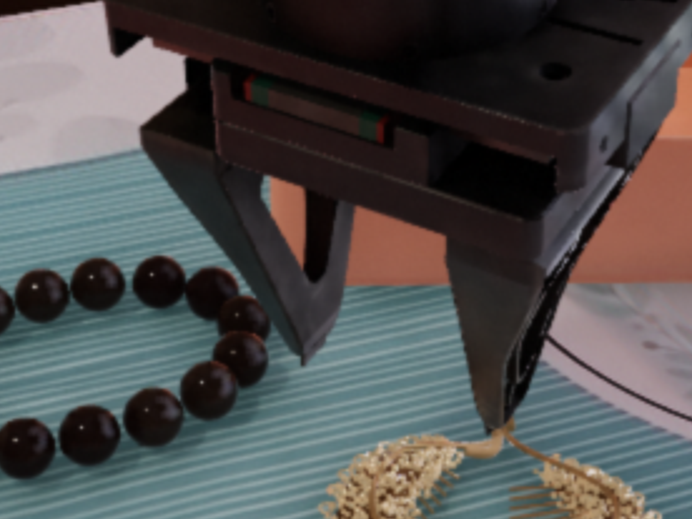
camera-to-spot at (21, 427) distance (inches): 16.0
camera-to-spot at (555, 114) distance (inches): 10.9
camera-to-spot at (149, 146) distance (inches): 12.9
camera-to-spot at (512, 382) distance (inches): 13.9
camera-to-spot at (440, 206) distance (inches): 11.6
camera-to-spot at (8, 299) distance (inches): 18.0
